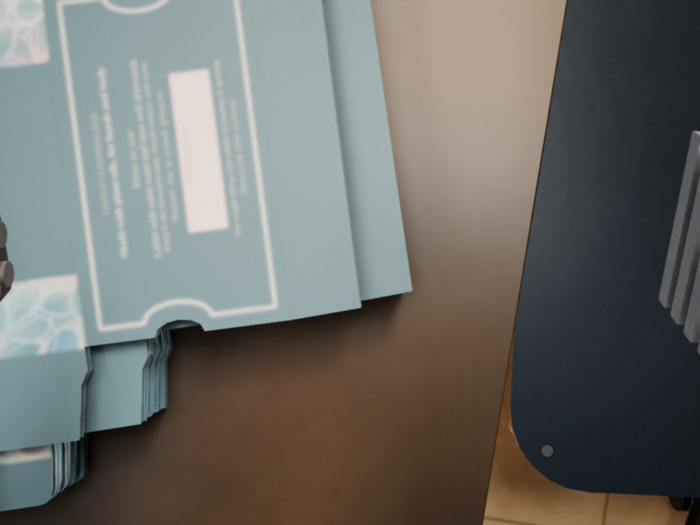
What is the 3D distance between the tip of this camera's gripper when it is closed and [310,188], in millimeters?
75

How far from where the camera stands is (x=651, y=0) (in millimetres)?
726

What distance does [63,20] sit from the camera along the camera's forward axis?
181 millimetres

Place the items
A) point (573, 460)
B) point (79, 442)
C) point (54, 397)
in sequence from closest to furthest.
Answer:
1. point (54, 397)
2. point (79, 442)
3. point (573, 460)

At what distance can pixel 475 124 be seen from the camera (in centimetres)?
21.3

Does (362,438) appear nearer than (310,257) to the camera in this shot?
No

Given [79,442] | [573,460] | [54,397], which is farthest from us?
[573,460]

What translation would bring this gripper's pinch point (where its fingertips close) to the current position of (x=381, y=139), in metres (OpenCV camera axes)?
(0.009, -0.017, 0.079)

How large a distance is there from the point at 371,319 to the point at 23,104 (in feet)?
0.324

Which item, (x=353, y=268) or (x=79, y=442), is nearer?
(x=353, y=268)

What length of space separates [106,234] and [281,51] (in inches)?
2.23

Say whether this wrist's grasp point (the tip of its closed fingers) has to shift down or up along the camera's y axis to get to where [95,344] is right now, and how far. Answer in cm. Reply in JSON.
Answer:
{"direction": "down", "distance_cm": 2.9}

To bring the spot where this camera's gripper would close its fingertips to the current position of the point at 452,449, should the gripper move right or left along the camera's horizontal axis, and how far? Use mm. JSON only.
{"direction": "right", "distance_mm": 28}

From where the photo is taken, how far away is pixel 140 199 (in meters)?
0.181

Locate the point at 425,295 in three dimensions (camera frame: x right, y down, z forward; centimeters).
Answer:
(2.0, 0.9, 21.3)

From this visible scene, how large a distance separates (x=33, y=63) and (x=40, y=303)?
54mm

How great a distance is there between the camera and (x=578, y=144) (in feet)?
2.375

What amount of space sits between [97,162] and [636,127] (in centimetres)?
63.6

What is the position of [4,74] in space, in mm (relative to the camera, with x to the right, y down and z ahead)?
(-77, -42, 181)

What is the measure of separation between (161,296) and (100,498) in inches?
2.60

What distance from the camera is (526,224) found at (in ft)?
0.700

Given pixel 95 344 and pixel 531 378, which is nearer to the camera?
pixel 95 344

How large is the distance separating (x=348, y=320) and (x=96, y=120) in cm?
8.0

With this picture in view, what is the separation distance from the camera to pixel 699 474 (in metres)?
0.723

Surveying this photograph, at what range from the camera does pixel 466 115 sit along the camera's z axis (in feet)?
0.700

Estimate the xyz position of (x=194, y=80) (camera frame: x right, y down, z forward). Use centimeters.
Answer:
(-3.5, -4.1, 18.1)

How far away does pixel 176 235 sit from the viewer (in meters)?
0.181
